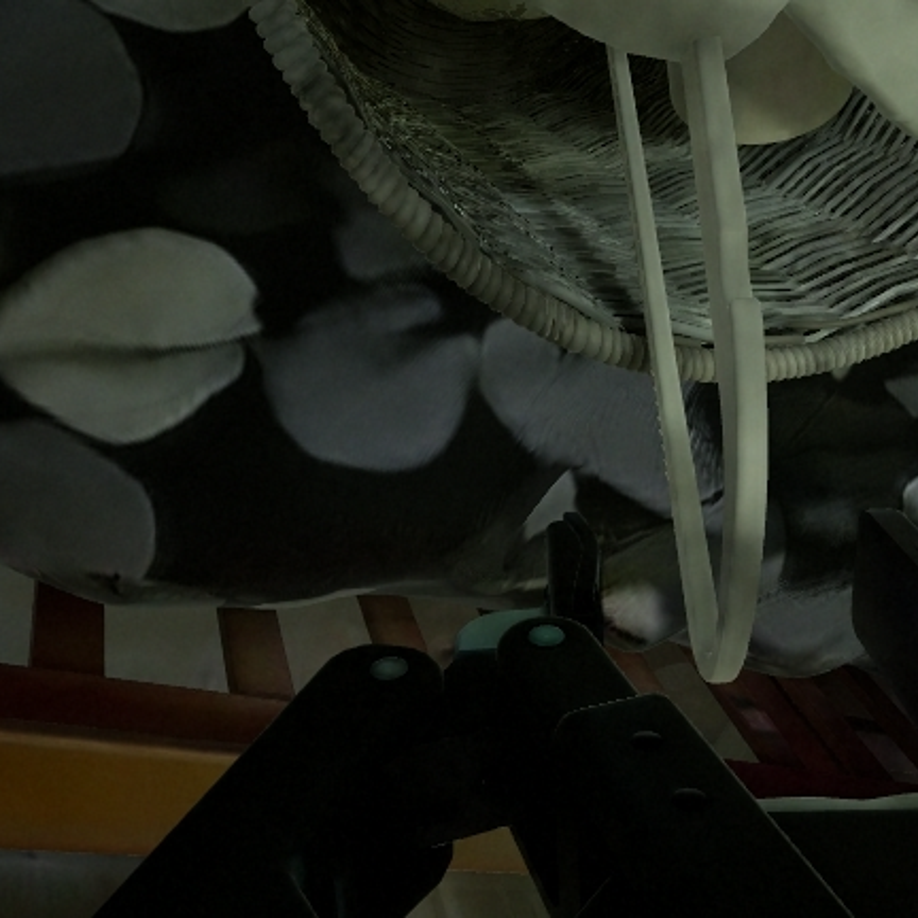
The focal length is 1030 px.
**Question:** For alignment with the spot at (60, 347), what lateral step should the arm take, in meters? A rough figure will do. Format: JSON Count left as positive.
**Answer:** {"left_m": 0.24}

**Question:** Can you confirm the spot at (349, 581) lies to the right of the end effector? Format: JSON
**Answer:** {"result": false}

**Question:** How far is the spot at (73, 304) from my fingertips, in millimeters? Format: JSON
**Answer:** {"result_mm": 379}

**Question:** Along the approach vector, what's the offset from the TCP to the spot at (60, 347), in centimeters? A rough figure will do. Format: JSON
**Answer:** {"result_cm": 30}

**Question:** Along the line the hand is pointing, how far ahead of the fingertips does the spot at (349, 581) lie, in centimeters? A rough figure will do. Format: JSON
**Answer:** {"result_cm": 36}

